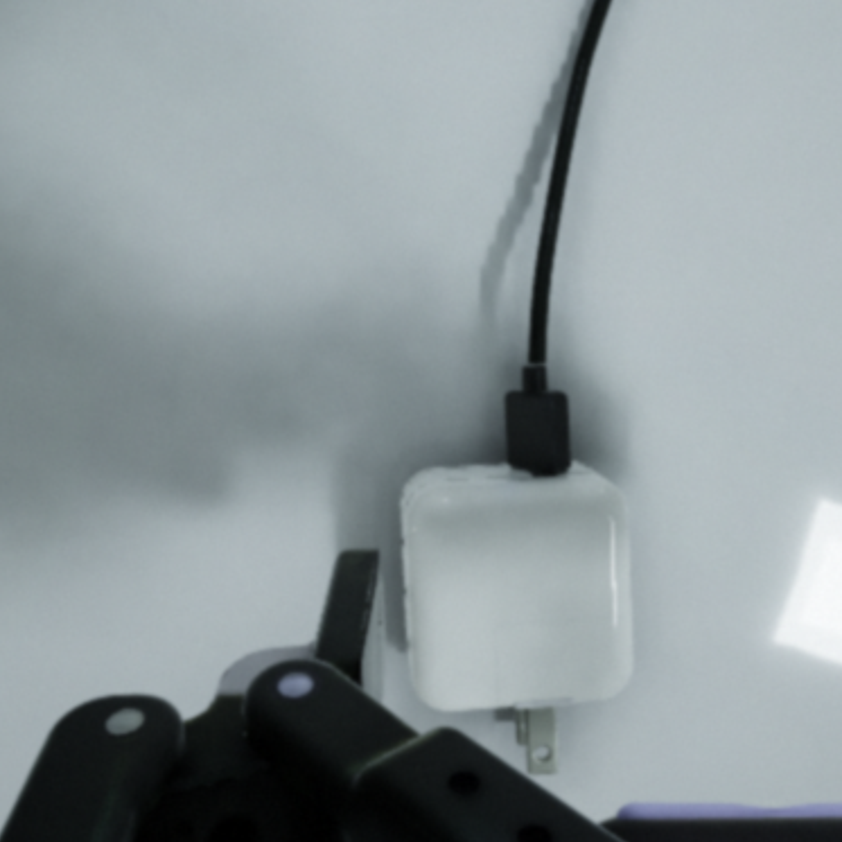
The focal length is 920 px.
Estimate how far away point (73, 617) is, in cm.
20.0
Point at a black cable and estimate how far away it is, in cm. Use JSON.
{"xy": [540, 308], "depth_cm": 19.1}
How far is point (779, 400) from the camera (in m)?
0.21
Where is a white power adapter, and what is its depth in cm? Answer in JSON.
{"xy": [533, 639], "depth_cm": 17.9}
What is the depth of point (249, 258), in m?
0.20
